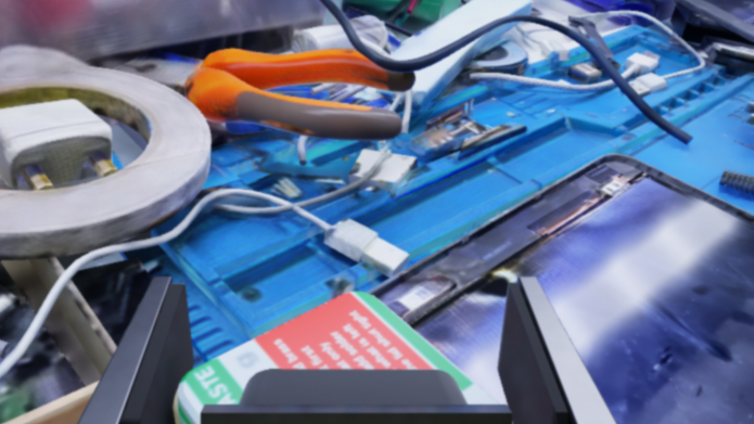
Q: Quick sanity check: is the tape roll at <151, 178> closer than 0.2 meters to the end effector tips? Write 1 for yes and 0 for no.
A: 1
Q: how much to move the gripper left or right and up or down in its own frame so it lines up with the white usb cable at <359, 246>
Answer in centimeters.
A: The in-plane displacement from the gripper axis to the white usb cable at <359, 246> amounts to 0.7 centimeters right and 4.0 centimeters down.
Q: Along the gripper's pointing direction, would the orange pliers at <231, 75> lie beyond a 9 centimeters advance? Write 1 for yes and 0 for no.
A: 1
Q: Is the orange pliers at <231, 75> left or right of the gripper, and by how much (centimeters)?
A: The lateral move that lines the hand up with the orange pliers at <231, 75> is 4.7 centimeters left.
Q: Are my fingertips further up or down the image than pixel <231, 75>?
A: In the image, the fingertips appear further down.
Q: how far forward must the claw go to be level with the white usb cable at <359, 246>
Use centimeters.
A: Only counting the approach direction, the white usb cable at <359, 246> is forward of the fingertip plane by 9.6 centimeters.
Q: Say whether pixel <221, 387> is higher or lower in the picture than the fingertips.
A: In the picture, pixel <221, 387> appears lower than the fingertips.
